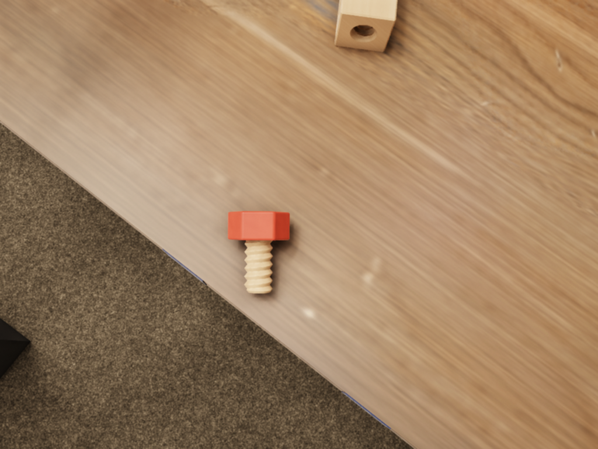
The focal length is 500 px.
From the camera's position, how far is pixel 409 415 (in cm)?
21.6

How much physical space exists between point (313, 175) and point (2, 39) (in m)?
0.172

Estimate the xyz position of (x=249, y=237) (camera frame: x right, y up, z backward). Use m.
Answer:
(-0.021, -0.005, -0.208)

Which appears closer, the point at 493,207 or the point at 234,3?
the point at 493,207

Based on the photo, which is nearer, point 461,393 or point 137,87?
point 461,393

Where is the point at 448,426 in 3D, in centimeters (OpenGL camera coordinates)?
(6.5, -8.7, -21.6)

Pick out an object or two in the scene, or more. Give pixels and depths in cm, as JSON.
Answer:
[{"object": "red screw", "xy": [258, 259], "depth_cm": 21.4}]

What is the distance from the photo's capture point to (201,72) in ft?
0.830

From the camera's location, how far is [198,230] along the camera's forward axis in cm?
23.2

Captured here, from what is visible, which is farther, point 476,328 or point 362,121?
point 362,121

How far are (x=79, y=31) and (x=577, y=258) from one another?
10.69 inches

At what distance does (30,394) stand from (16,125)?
83.0 cm

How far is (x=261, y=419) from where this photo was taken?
3.000 feet

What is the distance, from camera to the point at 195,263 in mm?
228

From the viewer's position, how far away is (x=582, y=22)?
27.3 centimetres

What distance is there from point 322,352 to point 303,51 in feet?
0.497

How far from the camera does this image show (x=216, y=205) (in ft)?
0.773

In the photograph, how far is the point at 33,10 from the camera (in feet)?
0.842
